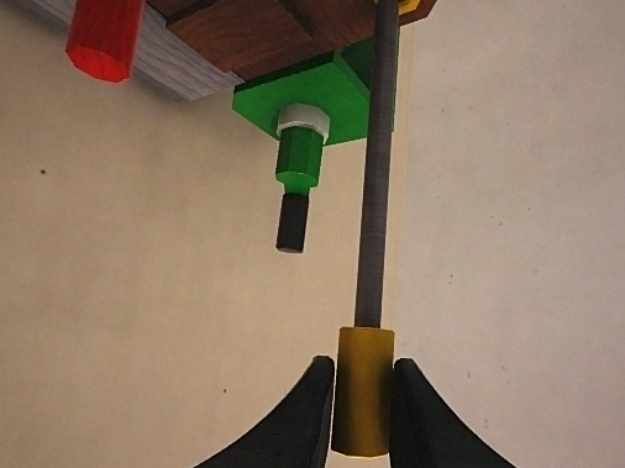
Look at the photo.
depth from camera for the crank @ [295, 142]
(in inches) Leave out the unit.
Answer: 8
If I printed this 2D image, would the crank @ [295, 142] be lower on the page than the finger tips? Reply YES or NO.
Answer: NO
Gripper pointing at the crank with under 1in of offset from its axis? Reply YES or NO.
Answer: NO
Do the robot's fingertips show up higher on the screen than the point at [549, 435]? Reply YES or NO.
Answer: YES
